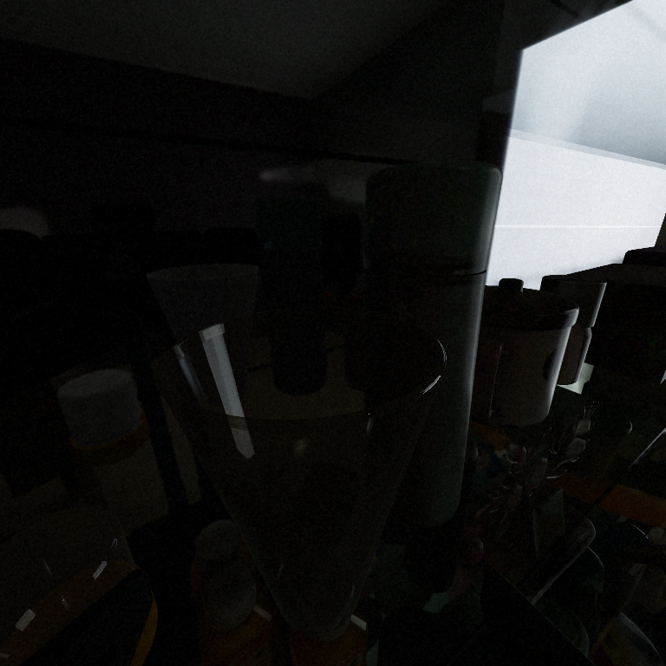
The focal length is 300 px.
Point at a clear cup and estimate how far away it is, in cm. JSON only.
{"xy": [343, 380], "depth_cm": 16.3}
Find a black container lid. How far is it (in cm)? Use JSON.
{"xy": [525, 303], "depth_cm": 24.8}
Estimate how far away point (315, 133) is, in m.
0.200
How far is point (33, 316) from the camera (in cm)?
15.4
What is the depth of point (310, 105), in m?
0.193
